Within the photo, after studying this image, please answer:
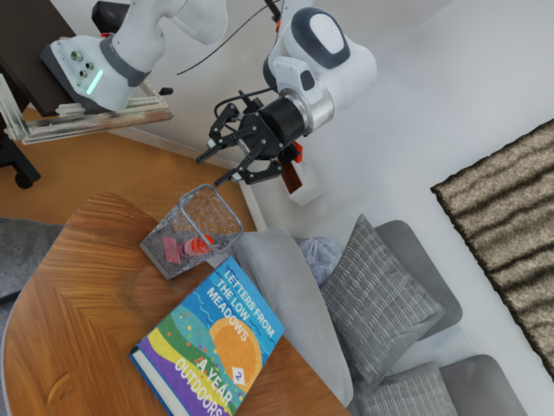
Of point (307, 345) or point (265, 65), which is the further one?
point (307, 345)

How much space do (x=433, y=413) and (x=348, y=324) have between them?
517 mm

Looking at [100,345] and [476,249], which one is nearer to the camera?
[100,345]

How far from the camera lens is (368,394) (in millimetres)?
1634

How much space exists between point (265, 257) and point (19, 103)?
890 mm

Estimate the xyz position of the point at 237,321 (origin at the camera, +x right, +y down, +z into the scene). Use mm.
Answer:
(-63, 181, 578)

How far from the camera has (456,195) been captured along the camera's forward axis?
2.003m

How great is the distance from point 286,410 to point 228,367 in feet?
0.583

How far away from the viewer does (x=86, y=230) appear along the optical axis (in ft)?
1.681

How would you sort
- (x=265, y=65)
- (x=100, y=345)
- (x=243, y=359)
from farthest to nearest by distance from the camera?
(x=265, y=65)
(x=243, y=359)
(x=100, y=345)

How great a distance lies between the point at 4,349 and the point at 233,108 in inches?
16.37

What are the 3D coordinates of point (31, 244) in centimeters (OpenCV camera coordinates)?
(-62.7, 9.4, 92.4)

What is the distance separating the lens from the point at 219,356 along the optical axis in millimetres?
519

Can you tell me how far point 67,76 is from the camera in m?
0.906

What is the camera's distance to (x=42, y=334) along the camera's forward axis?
15.84 inches

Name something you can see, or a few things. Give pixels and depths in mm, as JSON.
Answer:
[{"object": "blue colourful book", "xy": [177, 362], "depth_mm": 471}, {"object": "mesh pencil holder", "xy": [171, 270], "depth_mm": 580}, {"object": "large patterned pillow", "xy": [373, 279], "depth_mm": 1699}]

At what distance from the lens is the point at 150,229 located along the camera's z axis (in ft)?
1.981

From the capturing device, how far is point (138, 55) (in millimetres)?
876
